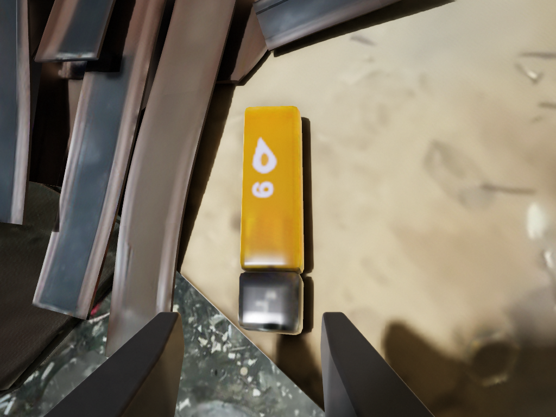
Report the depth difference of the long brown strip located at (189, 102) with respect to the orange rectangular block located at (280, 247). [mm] It's 22 mm farther away.
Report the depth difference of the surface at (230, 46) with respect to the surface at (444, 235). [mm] It's 33 mm farther away.
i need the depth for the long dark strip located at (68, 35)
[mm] Roughly 161 mm.
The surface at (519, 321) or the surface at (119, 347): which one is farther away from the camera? The surface at (119, 347) lies farther out.
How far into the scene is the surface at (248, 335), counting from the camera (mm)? 144 mm or so.
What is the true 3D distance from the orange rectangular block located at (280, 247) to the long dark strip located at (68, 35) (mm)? That's roughly 107 mm.
